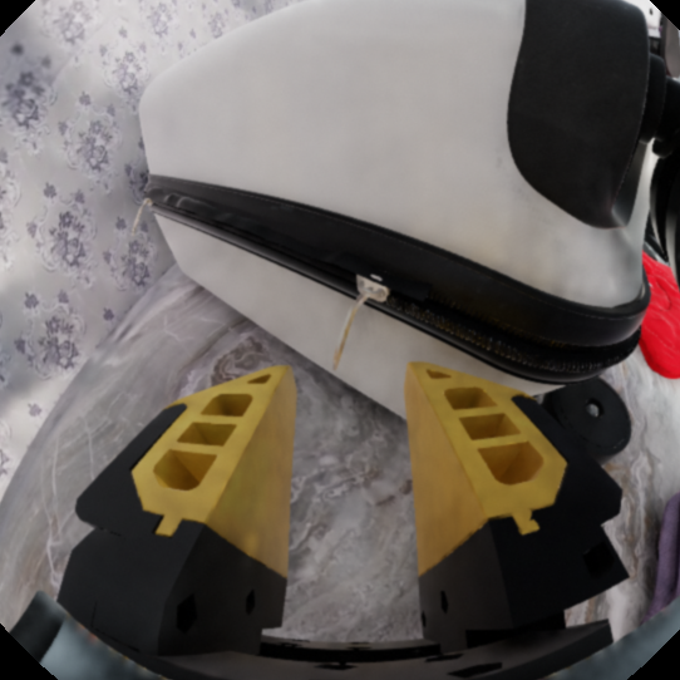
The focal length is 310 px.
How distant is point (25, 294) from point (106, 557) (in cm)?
24.7

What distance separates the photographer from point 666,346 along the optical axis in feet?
0.58

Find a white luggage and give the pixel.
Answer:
(439, 226)

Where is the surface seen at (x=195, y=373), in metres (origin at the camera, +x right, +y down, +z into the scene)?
(-0.104, 0.024, 0.207)

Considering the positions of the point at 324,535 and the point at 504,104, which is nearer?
the point at 504,104

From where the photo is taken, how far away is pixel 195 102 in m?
0.12

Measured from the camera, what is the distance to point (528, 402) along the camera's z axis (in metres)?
0.06

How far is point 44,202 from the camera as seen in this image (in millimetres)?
144

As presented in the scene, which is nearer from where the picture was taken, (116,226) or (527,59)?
(527,59)

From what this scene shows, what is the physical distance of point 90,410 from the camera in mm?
180

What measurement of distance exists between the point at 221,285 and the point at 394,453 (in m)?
0.17

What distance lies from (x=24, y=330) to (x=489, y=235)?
0.29 meters

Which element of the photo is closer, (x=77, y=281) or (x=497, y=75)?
(x=497, y=75)

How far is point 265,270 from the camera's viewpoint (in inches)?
5.98

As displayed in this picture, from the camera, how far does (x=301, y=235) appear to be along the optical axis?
0.11 meters

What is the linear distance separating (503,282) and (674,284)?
467mm

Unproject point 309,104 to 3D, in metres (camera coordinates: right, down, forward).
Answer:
(-0.010, -0.075, 0.080)

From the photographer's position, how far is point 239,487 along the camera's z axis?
48 millimetres
